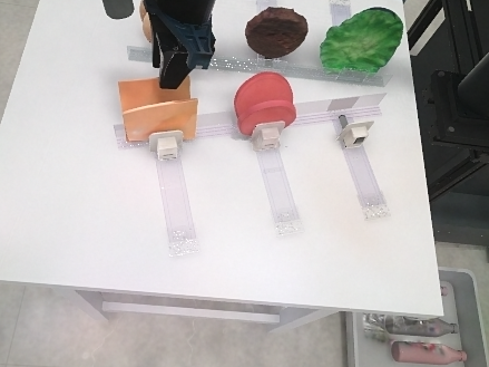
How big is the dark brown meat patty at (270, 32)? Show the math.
Physical size ≈ 8.9 cm
Opposite edges: (245, 32), (308, 32)
Size in pixels = 308 - 245 = 63 px
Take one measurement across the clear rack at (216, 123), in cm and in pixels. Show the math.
Physical size ≈ 15.6 cm
Opposite edges: (177, 130), (192, 254)
Size in pixels = √((192 - 177)² + (254 - 130)²) = 125 px
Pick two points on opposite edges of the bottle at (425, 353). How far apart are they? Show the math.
Physical size ≈ 22.2 cm
Opposite edges: (391, 351), (466, 356)
Size in pixels = √((466 - 391)² + (356 - 351)²) = 75 px
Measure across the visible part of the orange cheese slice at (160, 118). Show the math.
Physical size ≈ 8.8 cm
Opposite edges: (123, 120), (196, 118)
Size in pixels = √((196 - 123)² + (120 - 118)²) = 73 px
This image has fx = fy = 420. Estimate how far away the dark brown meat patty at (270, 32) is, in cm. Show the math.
Depth = focal length · physical size / size in pixels = 420 · 8.9 / 63 = 59.3 cm
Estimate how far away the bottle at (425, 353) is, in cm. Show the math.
Depth = focal length · physical size / size in pixels = 420 · 22.2 / 75 = 124.3 cm
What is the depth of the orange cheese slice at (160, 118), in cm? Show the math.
Depth = focal length · physical size / size in pixels = 420 · 8.8 / 73 = 50.6 cm
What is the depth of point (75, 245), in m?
0.51
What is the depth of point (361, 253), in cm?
55.5
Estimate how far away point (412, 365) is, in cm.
125.4
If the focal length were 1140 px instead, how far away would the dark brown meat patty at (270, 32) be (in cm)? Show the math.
Depth = focal length · physical size / size in pixels = 1140 · 8.9 / 63 = 161.0 cm
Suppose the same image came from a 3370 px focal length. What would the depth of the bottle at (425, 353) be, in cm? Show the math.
Depth = focal length · physical size / size in pixels = 3370 · 22.2 / 75 = 997.5 cm
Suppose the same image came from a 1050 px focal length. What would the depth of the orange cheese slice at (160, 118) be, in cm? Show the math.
Depth = focal length · physical size / size in pixels = 1050 · 8.8 / 73 = 126.6 cm
